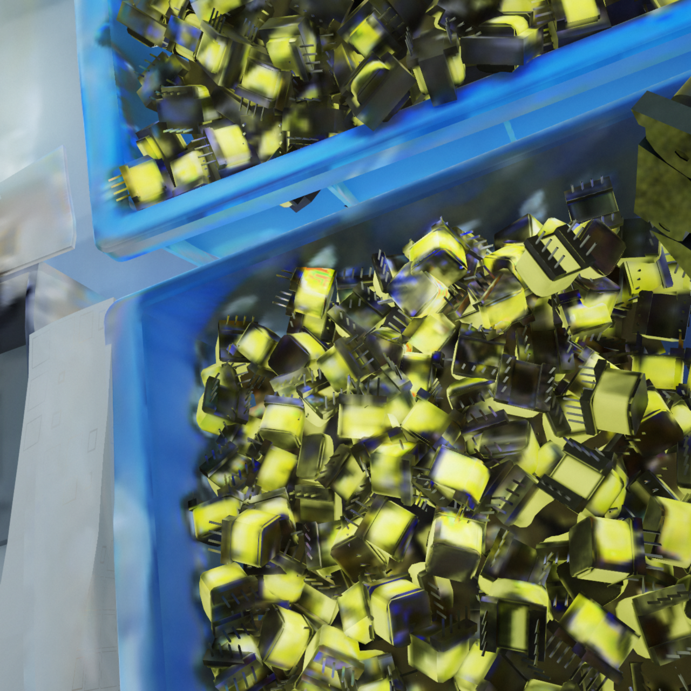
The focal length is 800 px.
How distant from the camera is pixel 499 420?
0.923 feet

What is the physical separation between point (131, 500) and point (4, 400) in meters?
0.17

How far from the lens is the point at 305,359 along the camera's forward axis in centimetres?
31.6

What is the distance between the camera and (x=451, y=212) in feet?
1.00

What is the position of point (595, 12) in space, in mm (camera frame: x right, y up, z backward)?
(90, 119, -287)

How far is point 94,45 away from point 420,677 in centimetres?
32.0

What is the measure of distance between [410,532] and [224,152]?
17.1cm

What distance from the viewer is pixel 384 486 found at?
277 mm

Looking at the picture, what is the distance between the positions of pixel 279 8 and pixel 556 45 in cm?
11.4

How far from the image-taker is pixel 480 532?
26.6cm

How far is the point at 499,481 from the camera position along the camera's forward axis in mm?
274

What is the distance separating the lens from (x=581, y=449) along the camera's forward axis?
0.25m

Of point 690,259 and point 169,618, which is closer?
point 690,259

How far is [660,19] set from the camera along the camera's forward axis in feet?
0.92

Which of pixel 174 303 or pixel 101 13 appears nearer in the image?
pixel 174 303

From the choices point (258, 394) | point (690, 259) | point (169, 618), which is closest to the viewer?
point (690, 259)

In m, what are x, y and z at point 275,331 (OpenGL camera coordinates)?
(-0.032, 0.006, -0.362)
